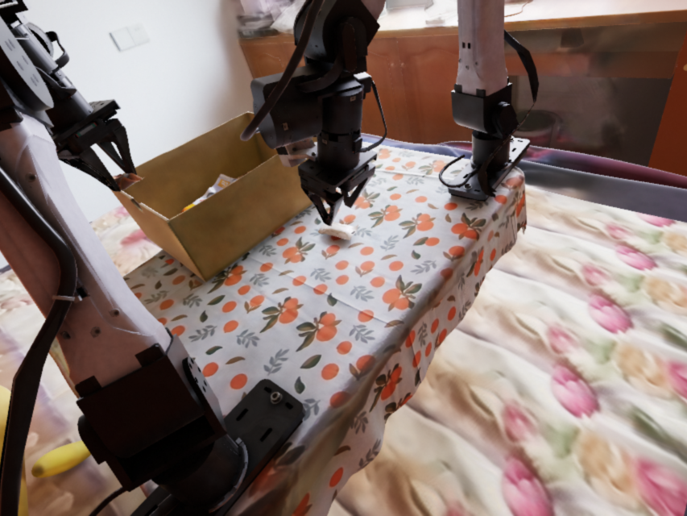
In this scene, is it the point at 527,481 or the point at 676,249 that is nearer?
the point at 527,481

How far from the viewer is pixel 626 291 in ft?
2.452

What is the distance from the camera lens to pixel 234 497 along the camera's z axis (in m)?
0.365

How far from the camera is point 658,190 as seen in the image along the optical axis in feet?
3.085

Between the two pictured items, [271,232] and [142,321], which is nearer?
[142,321]

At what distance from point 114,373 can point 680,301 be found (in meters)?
0.901

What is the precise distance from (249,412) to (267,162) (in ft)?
1.268

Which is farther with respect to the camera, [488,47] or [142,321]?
[488,47]

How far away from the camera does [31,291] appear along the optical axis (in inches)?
11.10

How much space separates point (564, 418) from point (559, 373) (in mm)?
80

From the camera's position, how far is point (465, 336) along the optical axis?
76.9 centimetres

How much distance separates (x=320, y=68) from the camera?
0.436 metres

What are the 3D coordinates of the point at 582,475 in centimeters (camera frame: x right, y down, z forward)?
(34.8, 31.5, 54.9)

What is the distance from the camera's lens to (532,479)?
56.3cm

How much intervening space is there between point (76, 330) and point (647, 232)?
1.051 meters

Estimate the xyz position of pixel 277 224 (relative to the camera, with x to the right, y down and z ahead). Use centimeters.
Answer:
(-11.6, -6.0, 70.1)

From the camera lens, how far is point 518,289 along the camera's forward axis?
2.687 ft
